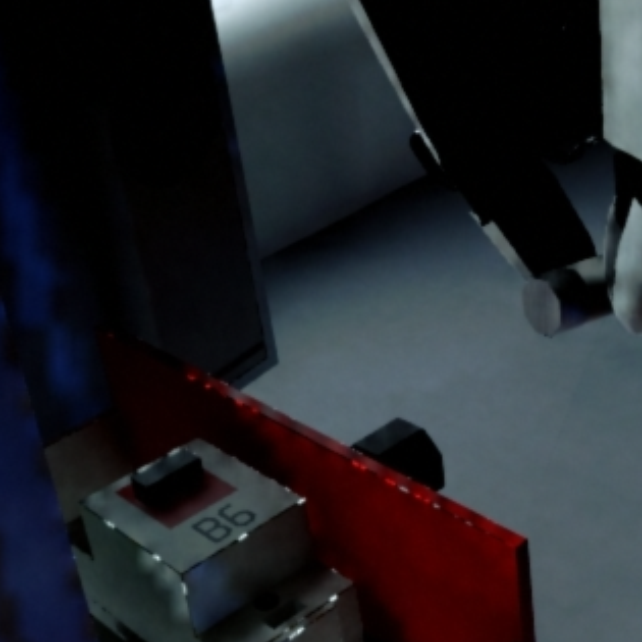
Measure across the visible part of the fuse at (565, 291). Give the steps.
Actual span ≈ 1.5 cm
Endpoints: (557, 267), (577, 327)
Span in the image = √((577 - 557)² + (327 - 267)²) = 63 px
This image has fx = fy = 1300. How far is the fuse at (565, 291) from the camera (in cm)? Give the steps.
Distance from the camera = focal length × actual span / span in the image = 1300 × 1.5 / 63 = 31.0 cm
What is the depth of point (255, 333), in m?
0.47
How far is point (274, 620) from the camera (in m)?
0.30
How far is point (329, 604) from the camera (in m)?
0.31
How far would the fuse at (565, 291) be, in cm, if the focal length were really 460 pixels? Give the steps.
Distance from the camera = focal length × actual span / span in the image = 460 × 1.5 / 63 = 11.0 cm
